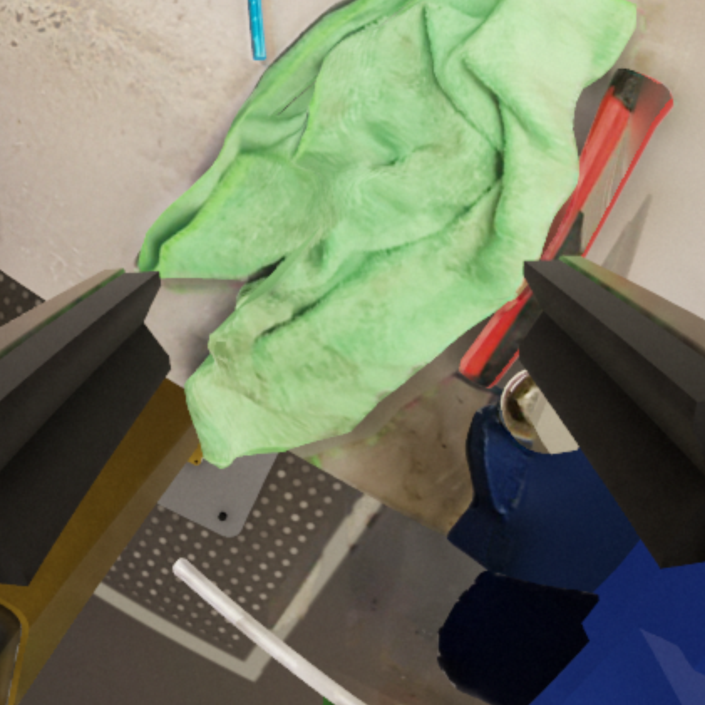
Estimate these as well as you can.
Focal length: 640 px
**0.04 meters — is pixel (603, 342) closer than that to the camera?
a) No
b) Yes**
a

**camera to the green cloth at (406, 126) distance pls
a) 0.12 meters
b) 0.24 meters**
b

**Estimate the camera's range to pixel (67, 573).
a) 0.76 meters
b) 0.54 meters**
b

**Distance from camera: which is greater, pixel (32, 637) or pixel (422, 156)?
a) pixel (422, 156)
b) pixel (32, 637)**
b

